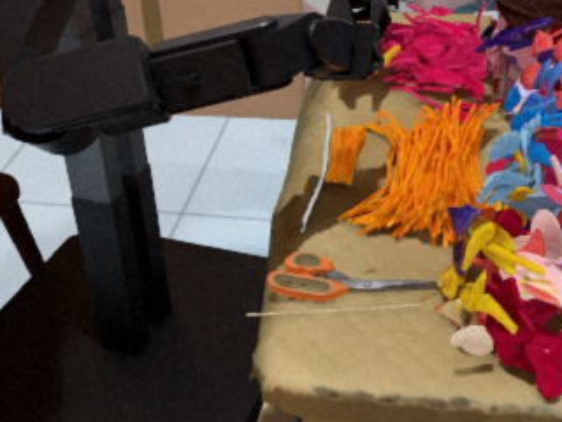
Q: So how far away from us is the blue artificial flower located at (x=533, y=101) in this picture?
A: Around 135 cm
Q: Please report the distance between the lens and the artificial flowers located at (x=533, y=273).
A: Around 111 cm
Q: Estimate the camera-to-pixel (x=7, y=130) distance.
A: Around 112 cm
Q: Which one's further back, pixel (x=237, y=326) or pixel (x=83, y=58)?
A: Pixel (x=237, y=326)
